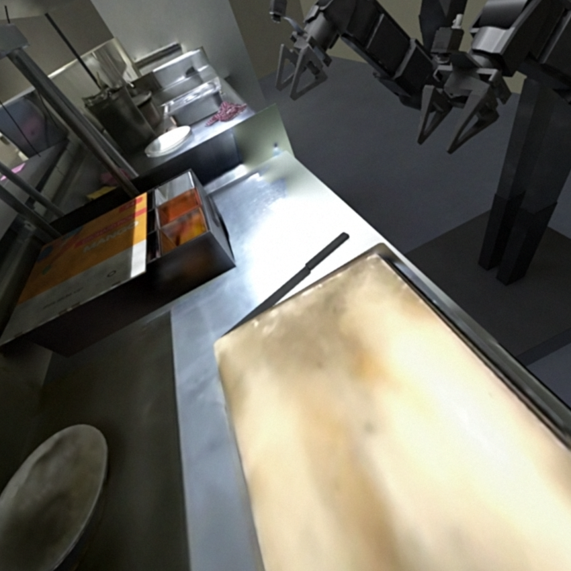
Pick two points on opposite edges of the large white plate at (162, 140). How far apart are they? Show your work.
Physical size ~ 22.4 cm
Edges: (145, 152), (190, 129)
Size in pixels = sqrt((190 - 145)**2 + (152 - 129)**2) = 51 px
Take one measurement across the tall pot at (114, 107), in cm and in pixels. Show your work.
Physical size ~ 18.4 cm
Edges: (106, 132), (139, 111)
Size in pixels = sqrt((139 - 106)**2 + (132 - 111)**2) = 39 px
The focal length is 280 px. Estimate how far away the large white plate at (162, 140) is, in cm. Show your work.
Depth = focal length * physical size / size in pixels = 280 * 22.4 / 51 = 123.0 cm
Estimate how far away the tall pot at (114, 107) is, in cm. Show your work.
Depth = focal length * physical size / size in pixels = 280 * 18.4 / 39 = 132.1 cm
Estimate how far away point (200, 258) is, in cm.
55.9
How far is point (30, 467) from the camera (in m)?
0.433
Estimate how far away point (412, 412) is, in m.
0.303
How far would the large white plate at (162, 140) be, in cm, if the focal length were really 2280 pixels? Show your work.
Depth = focal length * physical size / size in pixels = 2280 * 22.4 / 51 = 1001.4 cm
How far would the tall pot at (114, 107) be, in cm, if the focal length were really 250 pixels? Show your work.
Depth = focal length * physical size / size in pixels = 250 * 18.4 / 39 = 117.9 cm
